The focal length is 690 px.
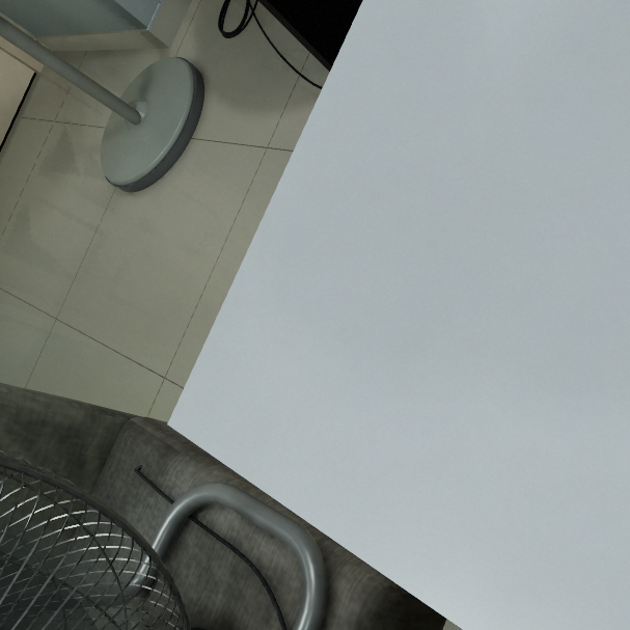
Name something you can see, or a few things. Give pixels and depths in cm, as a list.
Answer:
- stand fan [153, 142]: 194.6 cm

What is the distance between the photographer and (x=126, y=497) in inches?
32.94

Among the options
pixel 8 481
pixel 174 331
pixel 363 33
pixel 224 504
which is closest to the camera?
pixel 363 33

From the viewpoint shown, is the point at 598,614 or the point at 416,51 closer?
the point at 598,614

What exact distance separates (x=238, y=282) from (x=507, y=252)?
143 mm

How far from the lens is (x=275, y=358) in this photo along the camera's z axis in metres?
0.306

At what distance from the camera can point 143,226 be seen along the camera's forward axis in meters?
1.933

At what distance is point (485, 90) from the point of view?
0.281 meters

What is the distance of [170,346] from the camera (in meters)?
1.670

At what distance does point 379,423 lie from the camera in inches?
10.09

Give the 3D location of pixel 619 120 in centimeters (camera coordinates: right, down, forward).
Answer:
(10.6, -6.7, 23.6)

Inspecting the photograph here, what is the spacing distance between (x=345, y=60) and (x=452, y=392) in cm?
18.8

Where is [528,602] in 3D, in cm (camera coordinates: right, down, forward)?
(6.5, 8.7, 19.6)

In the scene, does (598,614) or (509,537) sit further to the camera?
(509,537)

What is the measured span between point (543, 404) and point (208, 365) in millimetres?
172

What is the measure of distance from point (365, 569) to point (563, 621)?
17.13 inches

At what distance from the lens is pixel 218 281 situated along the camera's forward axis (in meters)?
1.636

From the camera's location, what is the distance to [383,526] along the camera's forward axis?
0.784 ft
